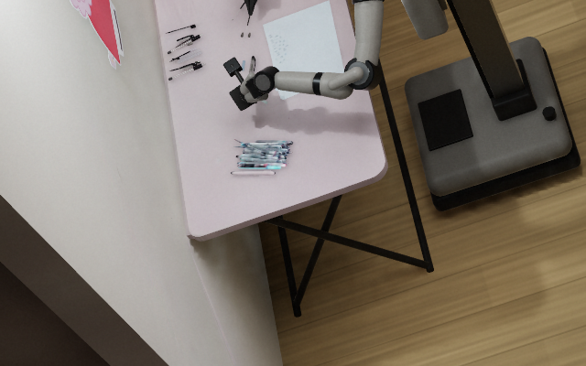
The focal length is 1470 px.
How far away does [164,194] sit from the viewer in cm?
415.1

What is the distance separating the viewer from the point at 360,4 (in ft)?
12.883

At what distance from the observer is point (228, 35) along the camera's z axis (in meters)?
4.558

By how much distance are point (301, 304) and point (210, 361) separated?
87.3 cm

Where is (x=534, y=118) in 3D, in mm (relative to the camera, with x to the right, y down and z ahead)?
(763, -204, 4665)

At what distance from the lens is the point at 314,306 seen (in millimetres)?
4832

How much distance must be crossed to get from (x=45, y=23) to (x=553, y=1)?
6.952ft

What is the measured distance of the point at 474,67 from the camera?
4855 mm

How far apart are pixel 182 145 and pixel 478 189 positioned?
3.230ft

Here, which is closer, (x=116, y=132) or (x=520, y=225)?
(x=116, y=132)

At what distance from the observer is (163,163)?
4.248 m

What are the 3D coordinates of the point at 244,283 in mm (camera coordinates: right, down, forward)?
(-154, 316, 4645)

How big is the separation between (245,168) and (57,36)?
2.536ft

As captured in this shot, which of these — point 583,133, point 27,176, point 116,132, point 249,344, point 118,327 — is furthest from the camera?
point 583,133

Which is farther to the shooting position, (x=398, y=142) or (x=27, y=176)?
(x=398, y=142)

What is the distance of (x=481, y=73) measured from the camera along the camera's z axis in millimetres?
4552

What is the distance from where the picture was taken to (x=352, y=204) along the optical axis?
499.0 centimetres

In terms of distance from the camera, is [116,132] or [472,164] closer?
[116,132]

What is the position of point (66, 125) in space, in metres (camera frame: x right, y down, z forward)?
(-0.549, -0.139, 3.570)

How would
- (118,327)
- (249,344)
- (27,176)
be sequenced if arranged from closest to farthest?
(27,176)
(118,327)
(249,344)

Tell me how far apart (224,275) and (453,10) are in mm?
1047

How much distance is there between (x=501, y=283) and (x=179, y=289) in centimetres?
115.4

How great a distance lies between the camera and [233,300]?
14.614ft
